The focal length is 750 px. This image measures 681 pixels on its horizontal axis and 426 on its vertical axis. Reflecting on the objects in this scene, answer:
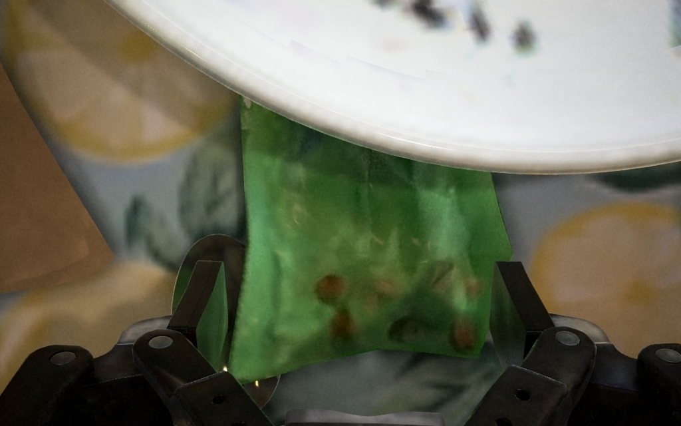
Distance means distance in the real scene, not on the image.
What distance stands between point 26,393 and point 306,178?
110 mm

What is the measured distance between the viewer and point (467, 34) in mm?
210

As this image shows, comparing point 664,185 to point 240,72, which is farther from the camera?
point 664,185

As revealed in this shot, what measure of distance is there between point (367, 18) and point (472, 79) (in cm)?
3.4

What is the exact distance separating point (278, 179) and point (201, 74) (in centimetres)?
4.4

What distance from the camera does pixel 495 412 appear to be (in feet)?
0.426

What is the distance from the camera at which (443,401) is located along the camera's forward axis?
26.7cm

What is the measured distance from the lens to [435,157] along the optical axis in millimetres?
178

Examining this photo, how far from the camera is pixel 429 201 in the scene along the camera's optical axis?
23.7 cm

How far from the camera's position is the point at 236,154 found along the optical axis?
24.4cm

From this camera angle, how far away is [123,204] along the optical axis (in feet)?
0.800

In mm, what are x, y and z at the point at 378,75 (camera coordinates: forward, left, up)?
(193, -10, 36)

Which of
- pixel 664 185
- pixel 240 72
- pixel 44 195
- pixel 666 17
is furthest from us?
pixel 664 185

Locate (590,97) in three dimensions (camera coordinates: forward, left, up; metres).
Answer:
(0.198, -0.066, 0.031)

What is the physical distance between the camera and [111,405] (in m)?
0.159

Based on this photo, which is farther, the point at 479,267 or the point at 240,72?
the point at 479,267

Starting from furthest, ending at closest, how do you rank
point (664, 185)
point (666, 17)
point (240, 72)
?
point (664, 185) > point (666, 17) > point (240, 72)

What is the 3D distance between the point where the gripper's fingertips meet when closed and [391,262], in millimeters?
25

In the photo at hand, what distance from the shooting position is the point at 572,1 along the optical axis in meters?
0.217

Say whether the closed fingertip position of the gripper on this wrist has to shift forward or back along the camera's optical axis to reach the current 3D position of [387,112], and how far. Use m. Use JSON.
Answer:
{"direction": "back", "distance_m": 0.032}

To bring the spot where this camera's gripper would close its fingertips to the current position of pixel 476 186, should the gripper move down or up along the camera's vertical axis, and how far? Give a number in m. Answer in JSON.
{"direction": "up", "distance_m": 0.028}

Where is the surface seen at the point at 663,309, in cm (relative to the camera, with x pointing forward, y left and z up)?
(26.8, -11.6, -3.5)

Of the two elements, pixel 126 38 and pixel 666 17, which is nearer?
pixel 666 17

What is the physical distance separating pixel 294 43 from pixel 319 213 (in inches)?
2.34

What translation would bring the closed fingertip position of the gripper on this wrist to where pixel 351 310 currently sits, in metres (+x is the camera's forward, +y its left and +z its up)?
(0.029, 0.002, -0.013)

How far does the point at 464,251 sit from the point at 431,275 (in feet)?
0.043

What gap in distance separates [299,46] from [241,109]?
0.049 metres
